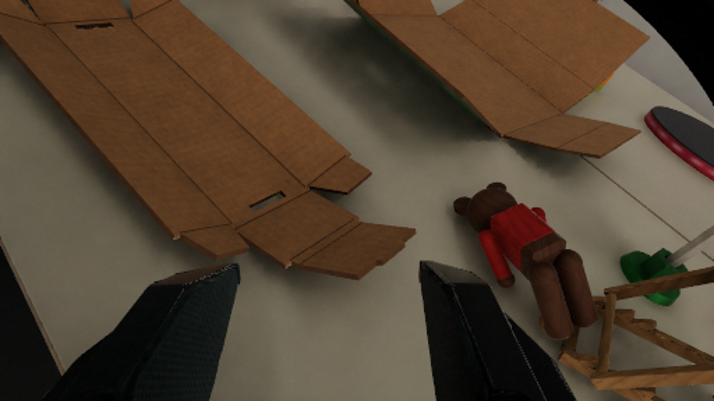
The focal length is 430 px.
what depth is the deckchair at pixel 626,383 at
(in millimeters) 190 millimetres
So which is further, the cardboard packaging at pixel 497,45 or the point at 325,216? the cardboard packaging at pixel 497,45
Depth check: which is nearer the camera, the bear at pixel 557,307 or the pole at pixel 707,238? the bear
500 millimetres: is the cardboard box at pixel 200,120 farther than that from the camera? no
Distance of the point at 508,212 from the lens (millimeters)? 232 millimetres
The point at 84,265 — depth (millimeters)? 164 millimetres
